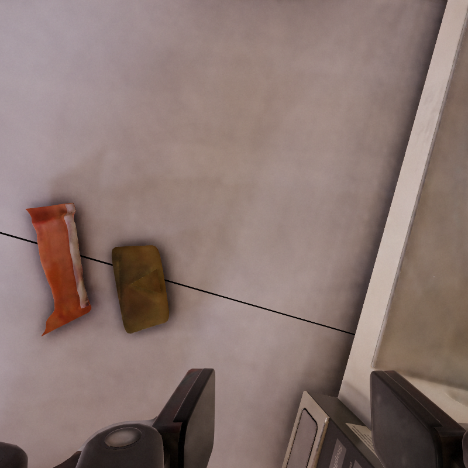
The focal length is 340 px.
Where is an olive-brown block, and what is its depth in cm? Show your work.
Pixel: (147, 276)
Endpoints: (134, 245), (147, 328)
Size in pixels = sqrt((147 - 134)^2 + (328 - 245)^2) = 84 px
Actual size ≈ 6.4 cm
Depth = focal length * actual size / size in pixels = 340 * 6.4 / 84 = 25.9 cm
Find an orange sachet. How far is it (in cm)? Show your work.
Pixel: (55, 246)
Endpoints: (52, 206), (66, 323)
Size in pixels = sqrt((66 - 52)^2 + (323 - 206)^2) = 118 px
Actual size ≈ 8.4 cm
Depth = focal length * actual size / size in pixels = 340 * 8.4 / 118 = 24.2 cm
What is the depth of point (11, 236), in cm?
24.1
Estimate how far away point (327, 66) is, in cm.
31.0
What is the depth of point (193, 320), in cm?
27.9
